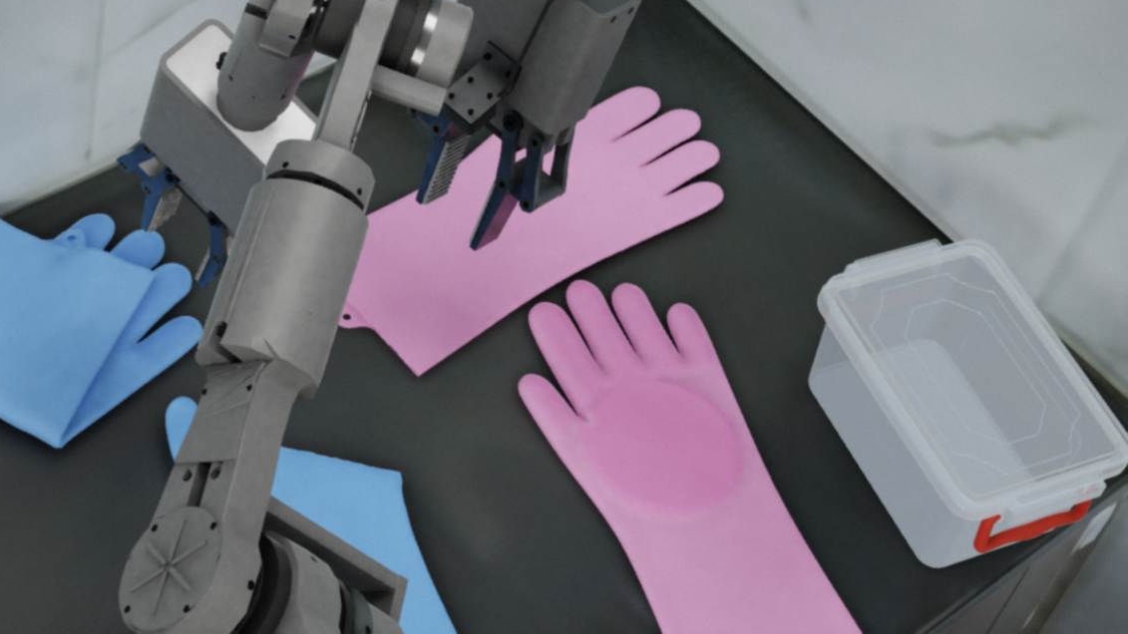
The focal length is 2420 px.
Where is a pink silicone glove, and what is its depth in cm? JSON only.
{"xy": [711, 491], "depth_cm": 157.2}
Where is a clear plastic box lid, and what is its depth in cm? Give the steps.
Pixel: (930, 352)
Edge pixels: (897, 248), (1061, 495)
Span in pixels = √((1061 - 897)² + (495 - 248)²) = 296 px
Real span ≈ 20.3 cm
Depth = focal length · real span / span in pixels = 2420 · 20.3 / 296 = 166.0 cm
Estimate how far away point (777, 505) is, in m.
1.580
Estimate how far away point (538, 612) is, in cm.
149.8
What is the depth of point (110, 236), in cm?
162.1
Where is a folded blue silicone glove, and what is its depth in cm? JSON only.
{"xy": [78, 361], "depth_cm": 153.8}
